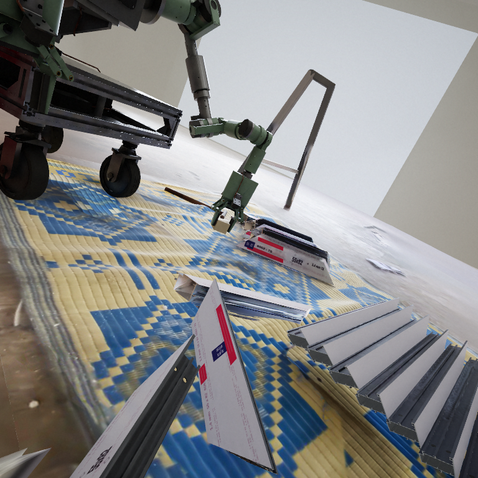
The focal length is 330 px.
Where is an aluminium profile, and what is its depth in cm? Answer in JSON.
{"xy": [218, 362], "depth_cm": 53.9}
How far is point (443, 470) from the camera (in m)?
0.560
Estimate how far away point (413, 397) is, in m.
0.689
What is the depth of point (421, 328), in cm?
105.9
